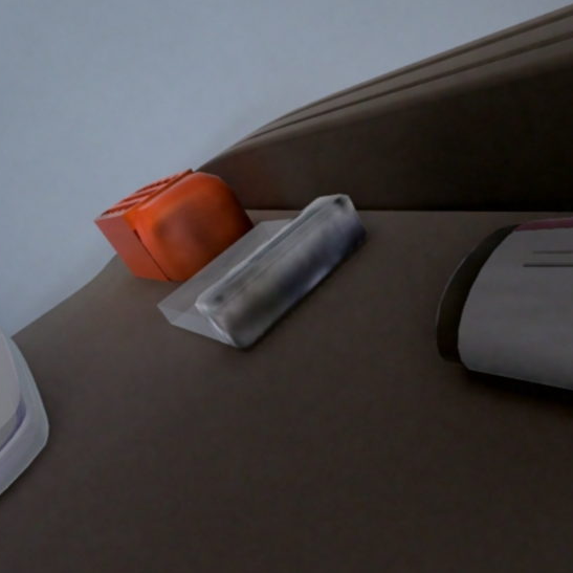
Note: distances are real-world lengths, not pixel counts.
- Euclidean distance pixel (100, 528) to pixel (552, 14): 13.4 cm
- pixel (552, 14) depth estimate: 10.1 cm
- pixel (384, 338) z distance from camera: 8.7 cm
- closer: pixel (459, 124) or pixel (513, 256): pixel (513, 256)
